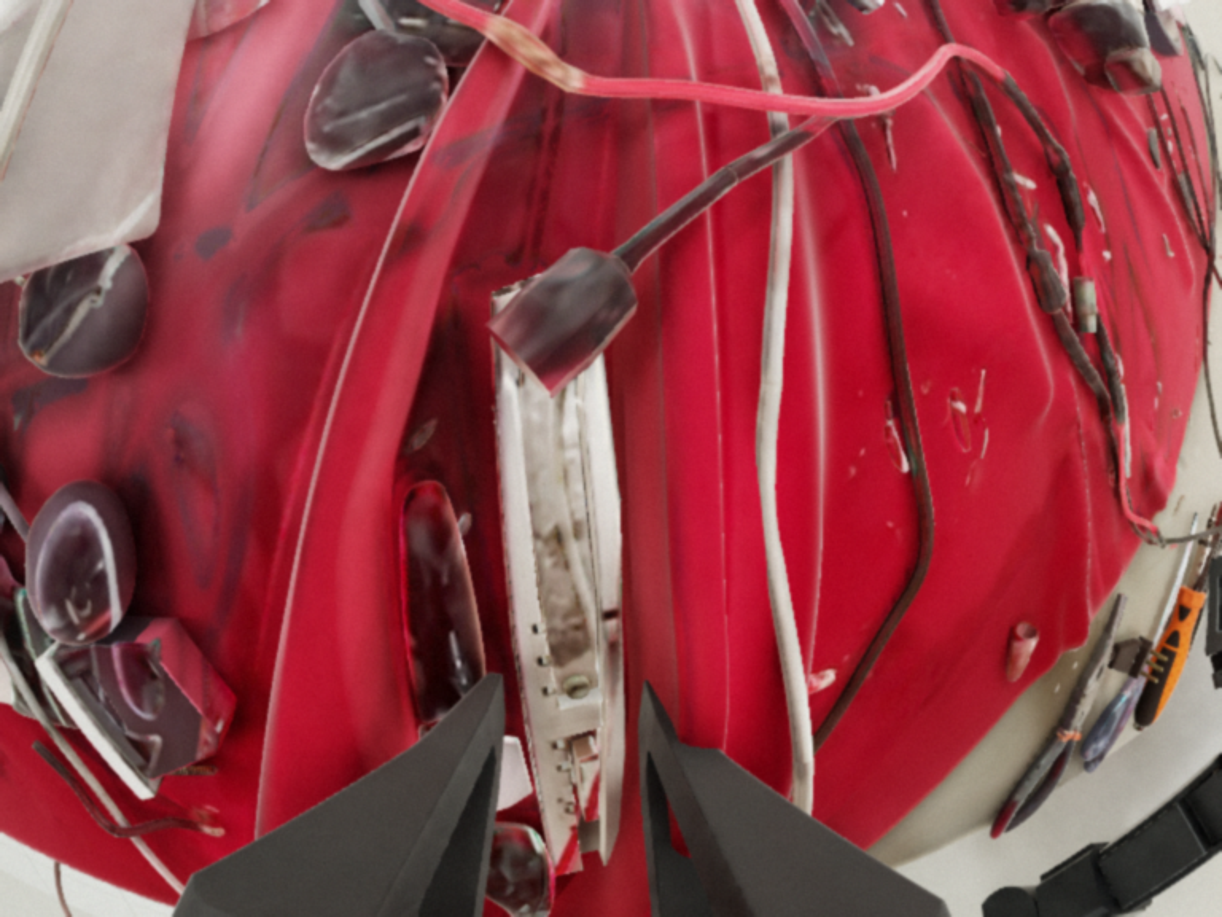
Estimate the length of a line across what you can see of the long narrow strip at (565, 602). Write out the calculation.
Real span ~ 2.3 cm
Endpoints: (507, 607), (621, 599)
Span in pixels = sqrt((621 - 507)**2 + (607 - 599)**2) = 114 px
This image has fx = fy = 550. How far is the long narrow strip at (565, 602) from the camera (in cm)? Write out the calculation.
Distance = focal length * real span / span in pixels = 550 * 2.3 / 114 = 11.1 cm
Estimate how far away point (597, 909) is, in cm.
11.8
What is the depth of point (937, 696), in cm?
17.4
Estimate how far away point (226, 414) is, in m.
0.097
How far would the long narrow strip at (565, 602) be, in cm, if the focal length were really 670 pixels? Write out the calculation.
Distance = focal length * real span / span in pixels = 670 * 2.3 / 114 = 13.5 cm
